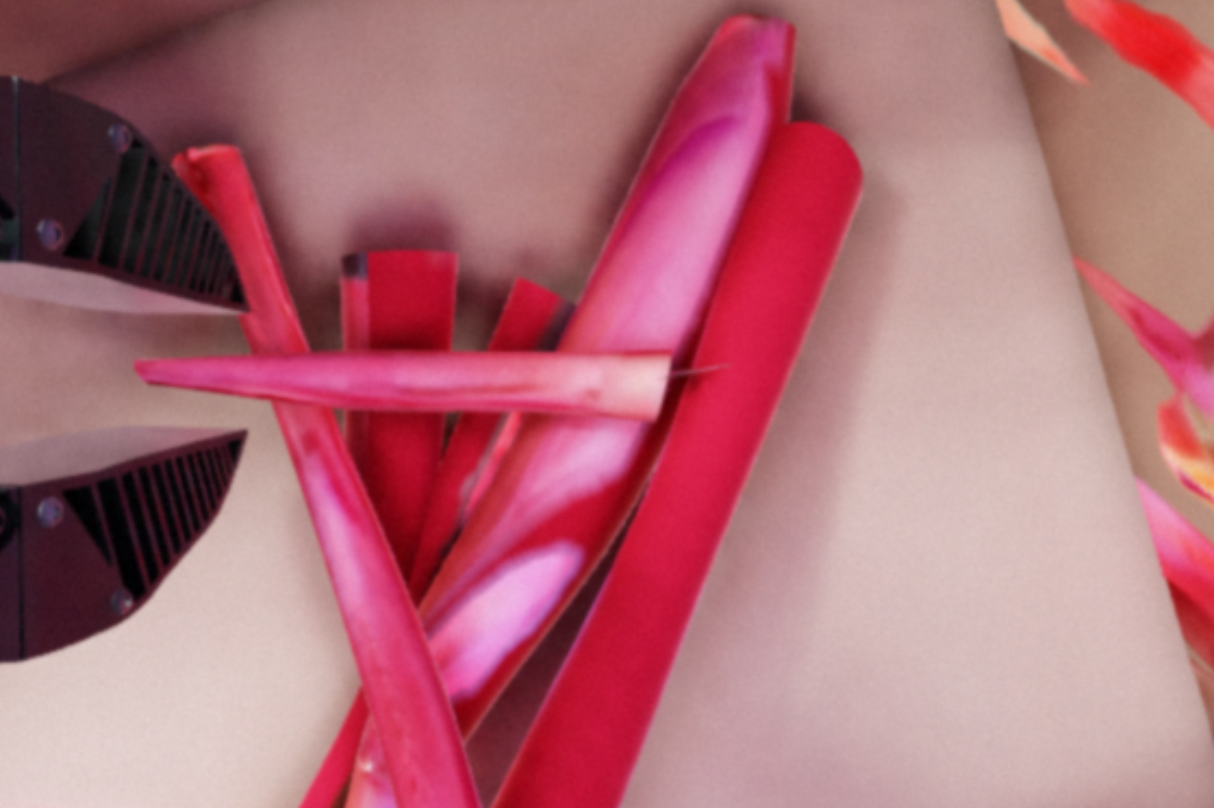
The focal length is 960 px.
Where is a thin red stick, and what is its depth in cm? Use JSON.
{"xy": [517, 383], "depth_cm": 17.6}
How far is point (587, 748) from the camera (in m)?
0.169
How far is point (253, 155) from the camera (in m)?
0.205
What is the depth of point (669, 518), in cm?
17.3
